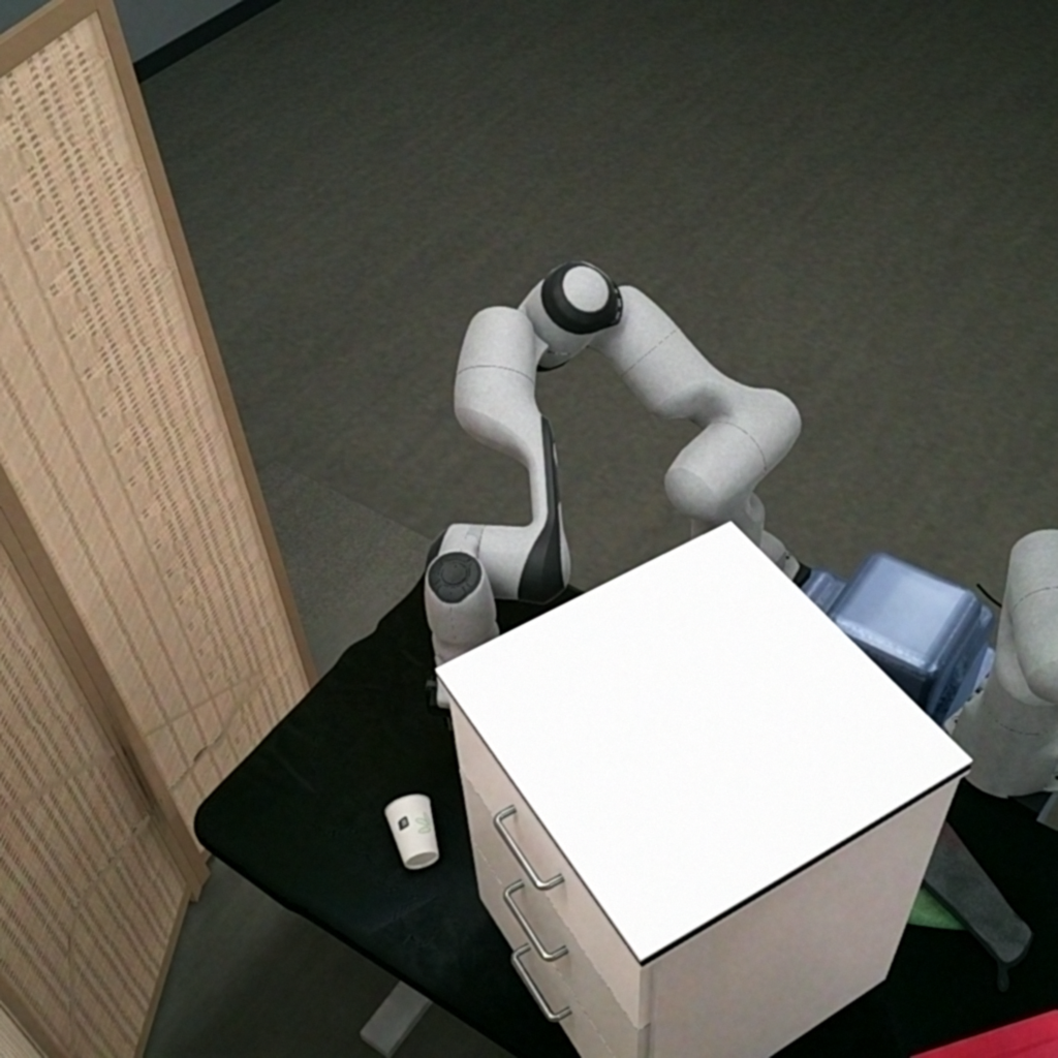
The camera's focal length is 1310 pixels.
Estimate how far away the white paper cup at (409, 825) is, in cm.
186.6
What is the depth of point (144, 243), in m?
1.950
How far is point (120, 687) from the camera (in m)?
2.231
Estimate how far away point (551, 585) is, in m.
1.693
